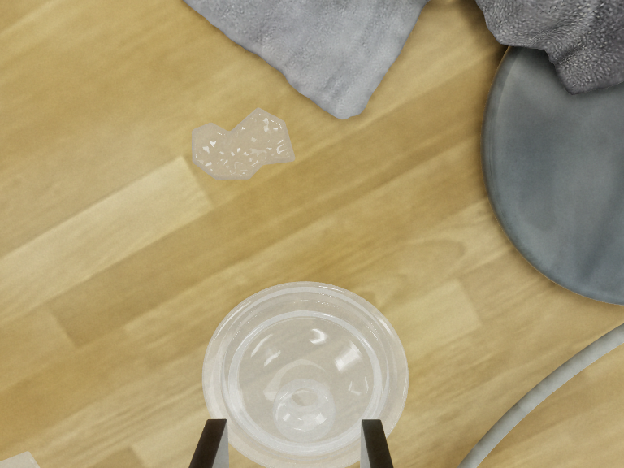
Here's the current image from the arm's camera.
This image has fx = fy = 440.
The camera is separated from the small clear plastic scrap seen at x=216, y=145 by 19.1 centimetres.
The depth at the spot at pixel x=506, y=80 is 18.1 centimetres.
The estimated depth of the spot at pixel x=66, y=232 from the camera is 20.0 centimetres.
The segment joining the small clear plastic scrap seen at x=216, y=145 and the spot at pixel x=222, y=280 has a length of 6.1 centimetres.
In camera coordinates, the lamp power cord seen at x=543, y=387 has a depth of 18.6 centimetres.
The depth of the spot at pixel x=192, y=219 is 19.9 centimetres.
From the look of it, the spot at pixel x=9, y=10 is 18.5 centimetres from the camera.
The range from the camera to the spot at pixel x=222, y=280 is 20.4 centimetres.
